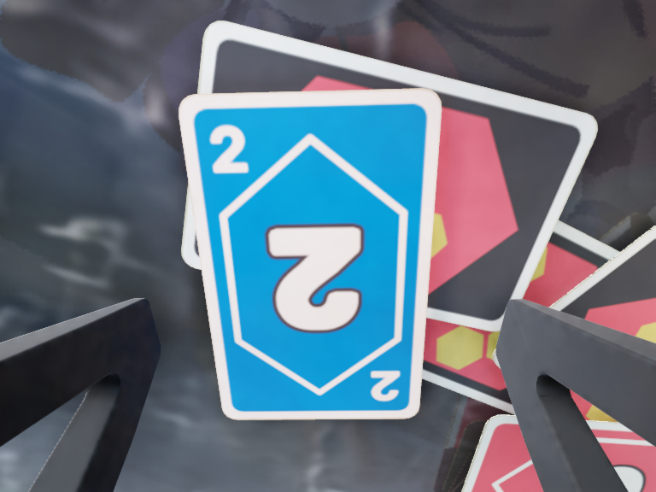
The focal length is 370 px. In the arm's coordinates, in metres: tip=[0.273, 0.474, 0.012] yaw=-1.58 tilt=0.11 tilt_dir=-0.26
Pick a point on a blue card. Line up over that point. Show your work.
Blue card: pixel (325, 184)
Where the gripper would land: (326, 288)
Error right in the image ≈ 0.000 m
Error up in the image ≈ 0.026 m
Image right, in the arm's axes = (cos(yaw), sin(yaw)) = (cos(-1.58), sin(-1.58)) = (-0.009, -1.000)
Image up, in the arm's axes = (-sin(yaw), cos(yaw)) = (1.000, -0.009)
Move = error right * image right + error up * image up = 0.000 * (-0.009, -1.000) + 0.026 * (1.000, -0.009) = (0.026, 0.000) m
Goal = tip + move = (0.273, 0.474) + (0.026, 0.000) = (0.299, 0.474) m
Distance to move = sqrt(0.026^2 + 0.000^2) = 0.026 m
Lined up before moving (within 0.02 m)? 0.026 >= 0.02, so no
